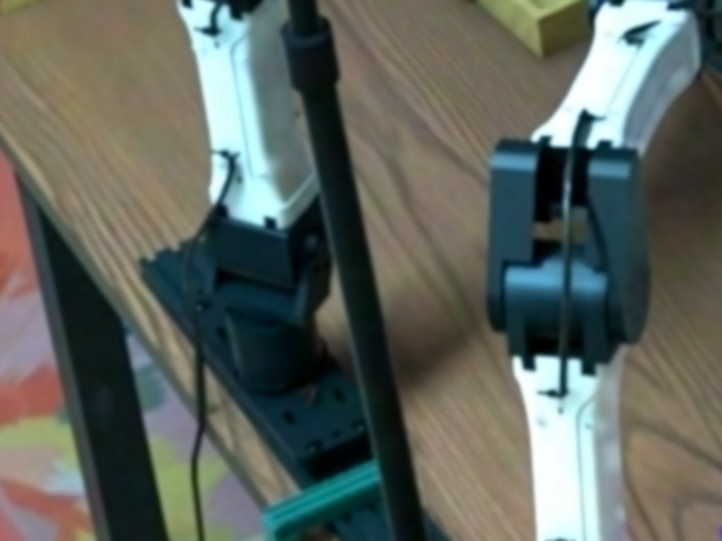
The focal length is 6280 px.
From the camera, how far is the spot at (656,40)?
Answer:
4.04 meters
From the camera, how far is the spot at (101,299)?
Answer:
5.07 meters
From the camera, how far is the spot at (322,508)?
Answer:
4.40 meters
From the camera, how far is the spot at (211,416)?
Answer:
4.54 meters
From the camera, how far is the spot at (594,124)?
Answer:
3.96 meters
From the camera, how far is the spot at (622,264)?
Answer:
3.92 meters
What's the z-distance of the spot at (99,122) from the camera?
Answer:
4.83 meters
